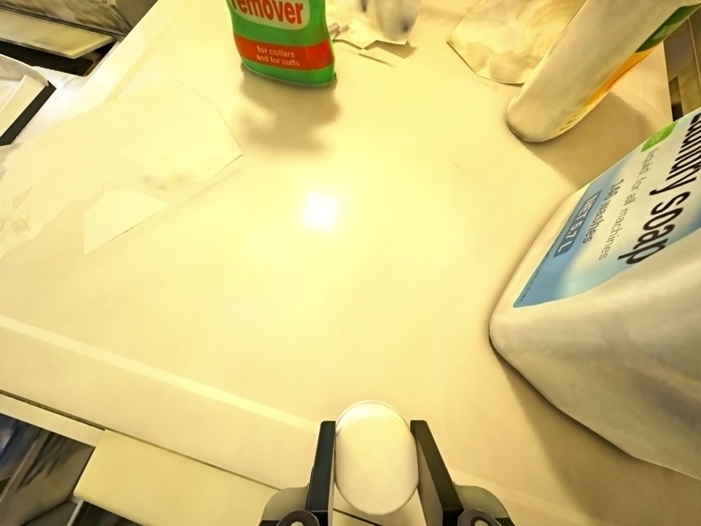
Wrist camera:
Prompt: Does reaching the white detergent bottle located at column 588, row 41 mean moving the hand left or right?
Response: Right for the white detergent bottle located at column 588, row 41.

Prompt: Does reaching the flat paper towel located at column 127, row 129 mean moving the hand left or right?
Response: Left for the flat paper towel located at column 127, row 129.

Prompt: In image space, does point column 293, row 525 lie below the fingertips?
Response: Yes.

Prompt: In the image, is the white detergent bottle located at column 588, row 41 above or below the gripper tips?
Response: In the image, the white detergent bottle located at column 588, row 41 is above the gripper tips.

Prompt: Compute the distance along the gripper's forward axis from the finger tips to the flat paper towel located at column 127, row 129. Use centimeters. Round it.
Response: About 19 cm, forward only.

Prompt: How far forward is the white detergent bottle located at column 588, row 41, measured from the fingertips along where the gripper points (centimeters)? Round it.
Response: 13 cm forward.

